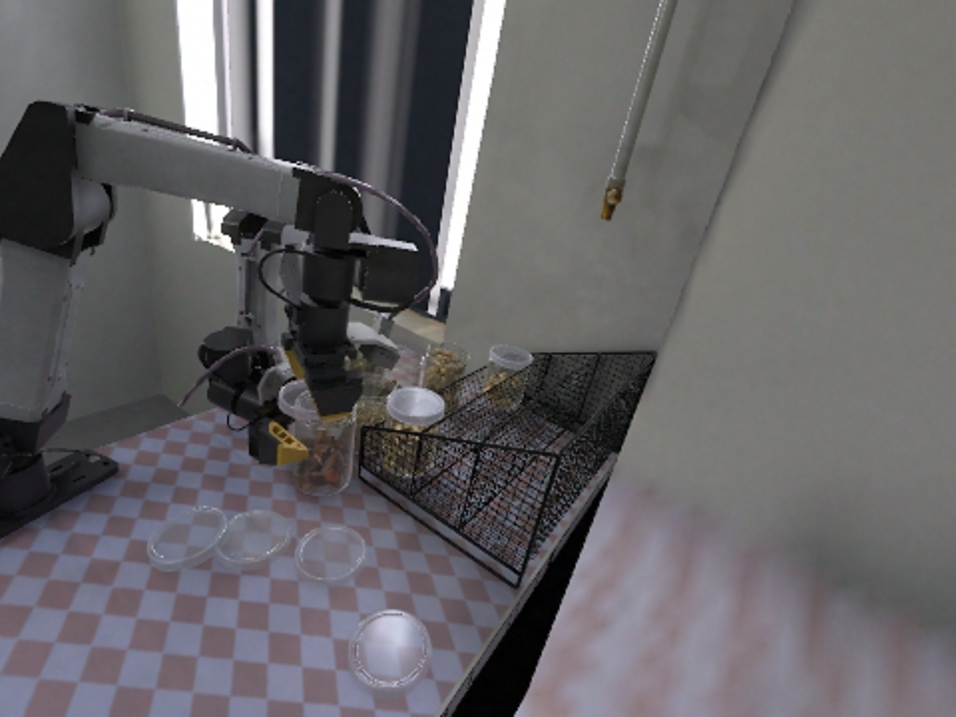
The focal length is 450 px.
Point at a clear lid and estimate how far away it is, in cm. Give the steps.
Location: (391, 656)
Edge pixels: (346, 655), (432, 655)
Size in pixels = 432 - 346 = 86 px
Actual size ≈ 8.6 cm
Depth = focal length * actual size / size in pixels = 450 * 8.6 / 86 = 45.0 cm
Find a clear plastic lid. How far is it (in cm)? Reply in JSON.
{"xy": [166, 550], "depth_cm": 51.0}
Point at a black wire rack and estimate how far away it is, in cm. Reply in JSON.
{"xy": [478, 453], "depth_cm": 54.0}
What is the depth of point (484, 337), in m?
1.016
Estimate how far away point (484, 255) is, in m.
0.964
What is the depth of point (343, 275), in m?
0.493
